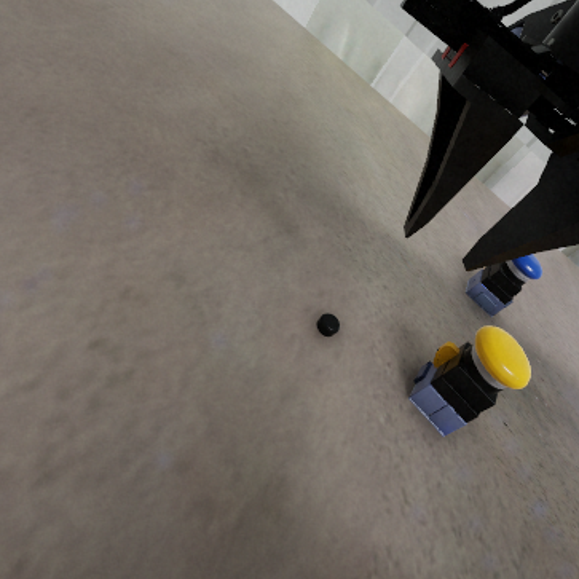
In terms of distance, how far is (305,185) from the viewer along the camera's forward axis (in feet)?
1.125

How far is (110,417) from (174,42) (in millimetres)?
368

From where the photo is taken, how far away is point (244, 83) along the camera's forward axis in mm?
408

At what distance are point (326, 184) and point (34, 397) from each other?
28.3cm

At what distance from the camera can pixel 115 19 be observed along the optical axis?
0.352 metres

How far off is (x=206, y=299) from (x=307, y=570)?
0.132 meters

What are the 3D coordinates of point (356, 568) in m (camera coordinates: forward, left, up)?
(0.171, -0.035, -0.118)

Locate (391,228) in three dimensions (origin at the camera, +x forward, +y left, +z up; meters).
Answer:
(0.377, -0.118, 0.068)

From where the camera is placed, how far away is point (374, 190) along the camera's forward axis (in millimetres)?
412

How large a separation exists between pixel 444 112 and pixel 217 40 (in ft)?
1.243

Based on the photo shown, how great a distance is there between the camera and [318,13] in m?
0.702

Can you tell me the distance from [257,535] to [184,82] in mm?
346

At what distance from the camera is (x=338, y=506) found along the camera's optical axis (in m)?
0.184

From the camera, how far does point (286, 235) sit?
0.939 ft

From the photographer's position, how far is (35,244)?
195mm

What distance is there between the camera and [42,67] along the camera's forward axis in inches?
10.56

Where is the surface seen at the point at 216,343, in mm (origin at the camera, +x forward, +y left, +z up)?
(206, 30, -24)
